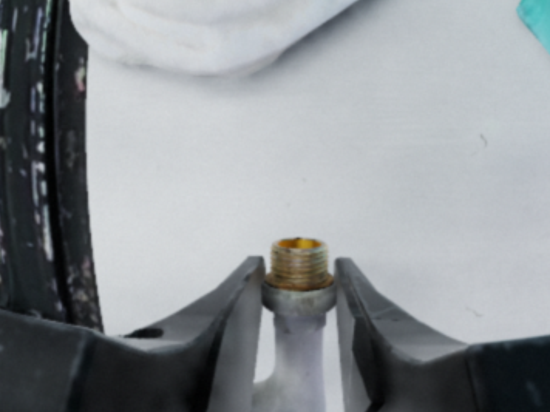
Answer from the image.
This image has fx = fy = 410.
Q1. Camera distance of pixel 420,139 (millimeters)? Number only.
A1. 278

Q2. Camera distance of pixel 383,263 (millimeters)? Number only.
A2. 294

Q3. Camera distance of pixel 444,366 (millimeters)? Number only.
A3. 39

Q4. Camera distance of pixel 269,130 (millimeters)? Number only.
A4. 288

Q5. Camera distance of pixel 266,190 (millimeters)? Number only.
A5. 295

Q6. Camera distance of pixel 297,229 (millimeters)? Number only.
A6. 297

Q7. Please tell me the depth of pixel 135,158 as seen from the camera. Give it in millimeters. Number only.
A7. 301

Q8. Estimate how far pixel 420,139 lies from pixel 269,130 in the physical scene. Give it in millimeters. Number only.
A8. 109

